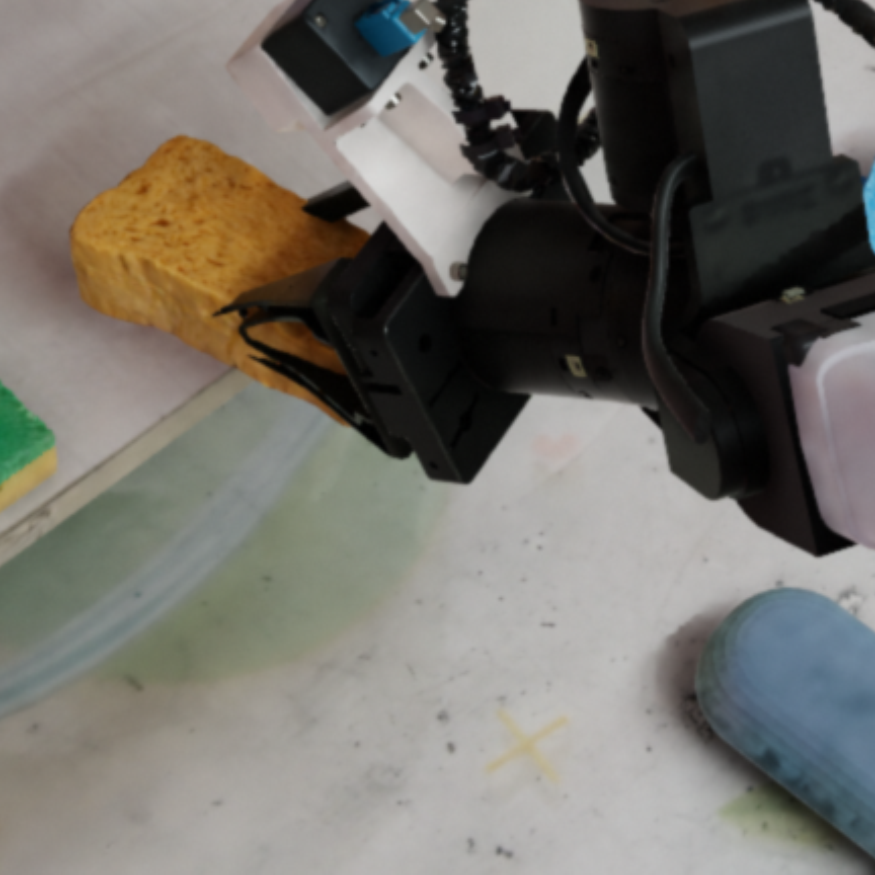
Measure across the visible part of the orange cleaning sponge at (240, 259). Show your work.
Real size ≈ 5.8 cm
Edge pixels: (199, 350), (276, 184)
Apparent size = sqrt((276 - 199)^2 + (350 - 184)^2) = 183 px
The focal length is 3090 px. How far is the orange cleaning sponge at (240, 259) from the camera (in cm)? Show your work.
Depth = focal length * real size / apparent size = 3090 * 5.8 / 183 = 97.9 cm
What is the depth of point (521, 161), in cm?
90.7
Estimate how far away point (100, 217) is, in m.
0.963
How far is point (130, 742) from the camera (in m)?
1.012
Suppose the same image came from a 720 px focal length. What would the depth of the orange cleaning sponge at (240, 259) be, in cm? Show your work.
Depth = focal length * real size / apparent size = 720 * 5.8 / 183 = 22.8 cm
